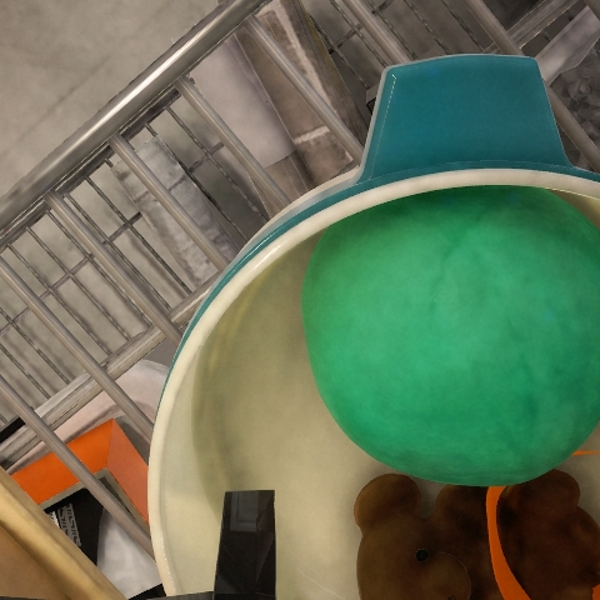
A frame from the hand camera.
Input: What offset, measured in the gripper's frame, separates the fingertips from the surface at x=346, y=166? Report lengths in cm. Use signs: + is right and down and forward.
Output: [-1.6, -4.2, +10.4]
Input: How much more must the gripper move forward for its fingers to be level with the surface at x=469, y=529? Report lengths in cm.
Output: 7.9
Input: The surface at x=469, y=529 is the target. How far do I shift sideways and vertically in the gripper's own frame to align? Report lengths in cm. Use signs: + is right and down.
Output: [+1.1, +3.6]
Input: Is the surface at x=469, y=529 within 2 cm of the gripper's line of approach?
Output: No.
